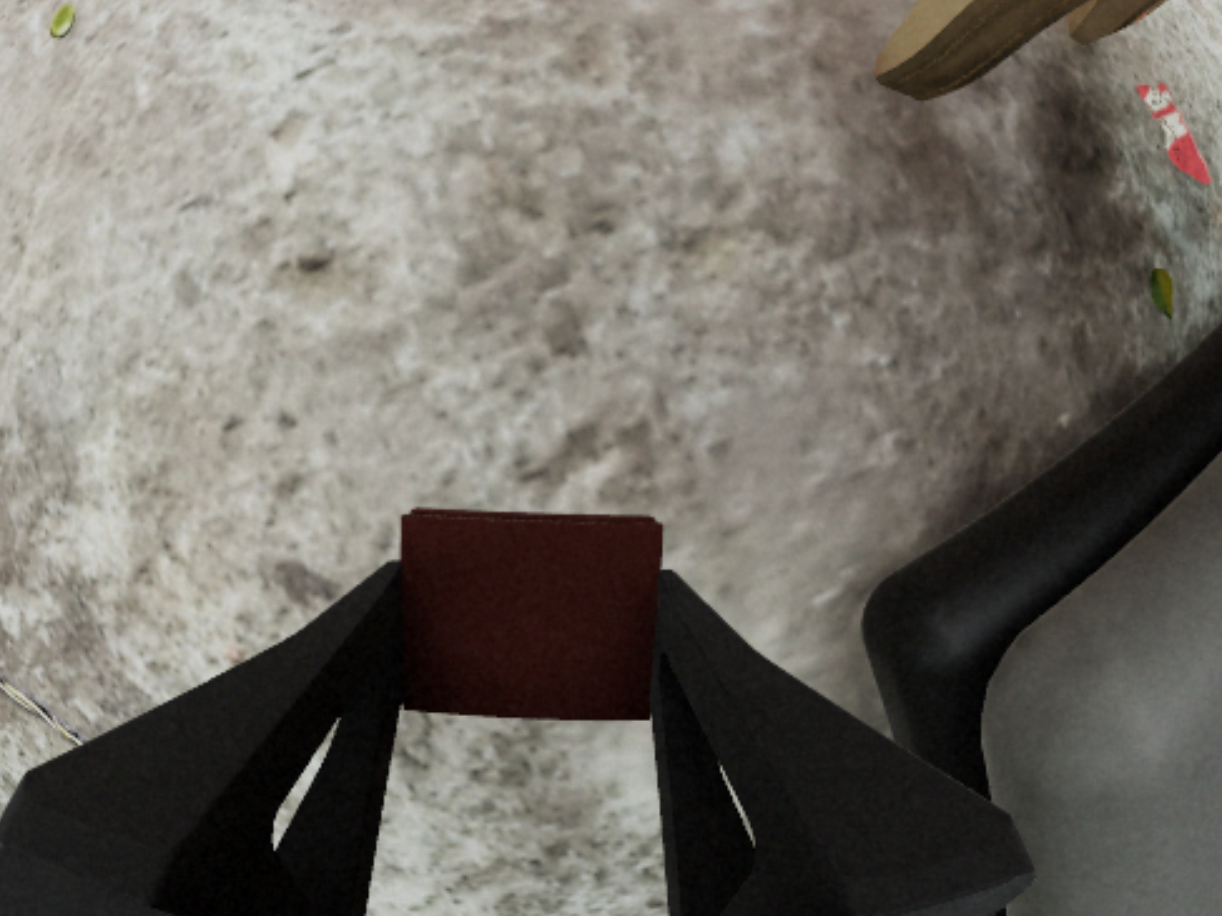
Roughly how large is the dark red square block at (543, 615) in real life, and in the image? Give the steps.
Real size ≈ 4.3 cm
Endpoints: (401, 610), (654, 619)
Apparent size = √((654 - 401)² + (619 - 610)²) = 253 px
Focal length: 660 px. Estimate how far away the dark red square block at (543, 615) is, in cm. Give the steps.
Distance = focal length × real size / apparent size = 660 × 4.3 / 253 = 11.2 cm
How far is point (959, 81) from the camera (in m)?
0.238
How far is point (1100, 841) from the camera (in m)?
0.108
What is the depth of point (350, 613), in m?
0.084
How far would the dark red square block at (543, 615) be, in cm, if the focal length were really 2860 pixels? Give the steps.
Distance = focal length × real size / apparent size = 2860 × 4.3 / 253 = 48.6 cm
